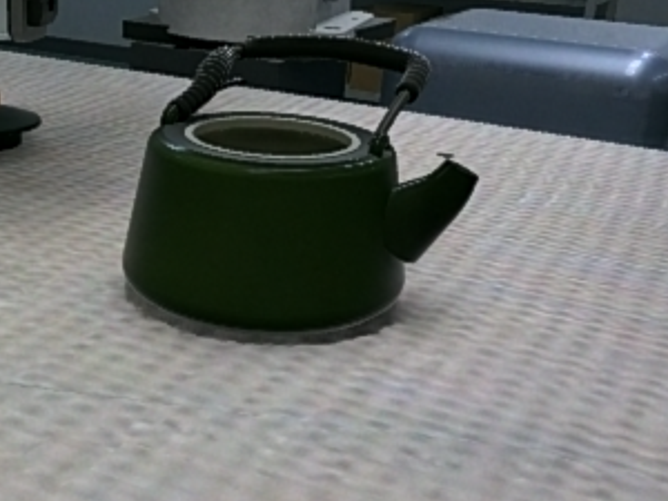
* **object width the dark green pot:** 101 millimeters
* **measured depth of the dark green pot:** 332 millimeters
